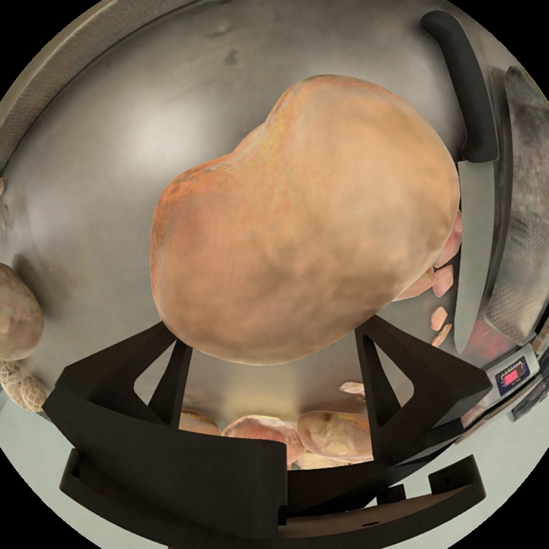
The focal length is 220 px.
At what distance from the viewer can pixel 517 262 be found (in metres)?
0.128

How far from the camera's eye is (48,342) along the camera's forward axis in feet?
0.806

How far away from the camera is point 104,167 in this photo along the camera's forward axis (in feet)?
0.403

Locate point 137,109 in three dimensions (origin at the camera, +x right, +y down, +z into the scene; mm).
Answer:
(-95, -114, 104)

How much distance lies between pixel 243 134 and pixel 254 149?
6.8 cm

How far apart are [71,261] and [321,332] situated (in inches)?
9.67

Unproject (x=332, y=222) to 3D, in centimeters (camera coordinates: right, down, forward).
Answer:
(1.5, -1.3, 5.5)

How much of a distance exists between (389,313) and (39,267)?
40.7cm

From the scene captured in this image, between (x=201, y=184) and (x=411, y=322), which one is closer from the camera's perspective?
(x=201, y=184)

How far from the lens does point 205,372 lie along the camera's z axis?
0.244 m

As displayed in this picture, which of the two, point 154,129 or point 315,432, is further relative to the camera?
point 315,432

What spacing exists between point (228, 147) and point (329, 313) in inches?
4.60

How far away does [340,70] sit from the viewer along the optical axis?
95 millimetres

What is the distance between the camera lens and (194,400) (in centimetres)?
28.8

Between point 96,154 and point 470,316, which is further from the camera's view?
point 470,316

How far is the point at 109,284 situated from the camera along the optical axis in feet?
0.584

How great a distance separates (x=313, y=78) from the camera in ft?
0.161
